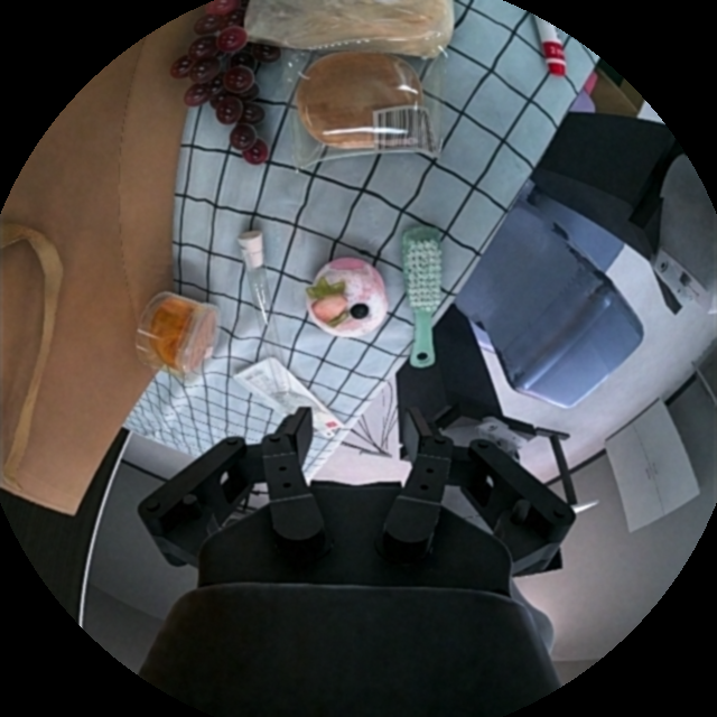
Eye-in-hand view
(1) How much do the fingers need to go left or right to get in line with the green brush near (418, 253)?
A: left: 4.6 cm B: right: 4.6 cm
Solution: B
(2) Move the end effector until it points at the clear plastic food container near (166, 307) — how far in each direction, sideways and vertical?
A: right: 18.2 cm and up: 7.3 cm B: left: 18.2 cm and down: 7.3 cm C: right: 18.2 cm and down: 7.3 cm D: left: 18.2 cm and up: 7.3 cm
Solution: D
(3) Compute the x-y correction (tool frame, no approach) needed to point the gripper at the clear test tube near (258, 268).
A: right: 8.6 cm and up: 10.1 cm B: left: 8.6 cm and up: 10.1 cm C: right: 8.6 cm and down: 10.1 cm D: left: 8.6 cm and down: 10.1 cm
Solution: B
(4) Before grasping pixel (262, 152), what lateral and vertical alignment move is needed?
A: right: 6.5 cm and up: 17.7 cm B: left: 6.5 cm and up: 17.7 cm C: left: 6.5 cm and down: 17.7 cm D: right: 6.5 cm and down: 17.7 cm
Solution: B
